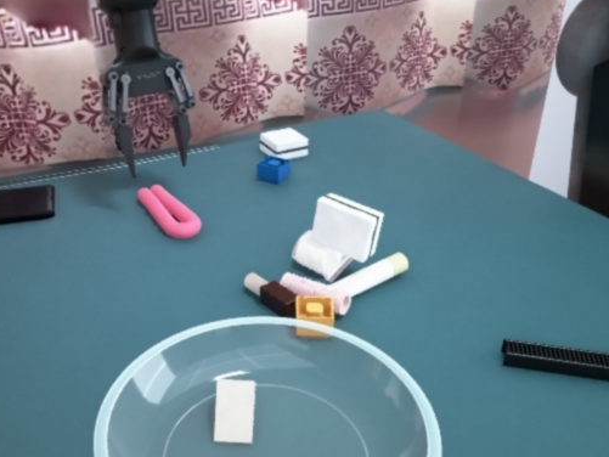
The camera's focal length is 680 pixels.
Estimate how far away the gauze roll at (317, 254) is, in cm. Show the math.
Real size ~ 5.5 cm
Opposite edges: (296, 240), (341, 271)
Apparent size = sqrt((341 - 296)**2 + (271 - 240)**2) = 55 px
Distance = focal length * real size / apparent size = 680 * 5.5 / 55 = 68.0 cm
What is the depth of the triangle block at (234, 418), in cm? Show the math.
Real size ~ 4.3 cm
Opposite edges: (233, 442), (236, 380)
Apparent size = sqrt((236 - 233)**2 + (442 - 380)**2) = 62 px
Distance = focal length * real size / apparent size = 680 * 4.3 / 62 = 47.2 cm
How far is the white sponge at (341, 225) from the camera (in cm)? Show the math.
Real size ~ 6.4 cm
Opposite edges: (315, 215), (377, 240)
Apparent size = sqrt((377 - 315)**2 + (240 - 215)**2) = 67 px
Distance = focal length * real size / apparent size = 680 * 6.4 / 67 = 65.0 cm
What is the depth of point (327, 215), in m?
0.651
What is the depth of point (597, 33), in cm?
79.1
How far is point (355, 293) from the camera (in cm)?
64.3
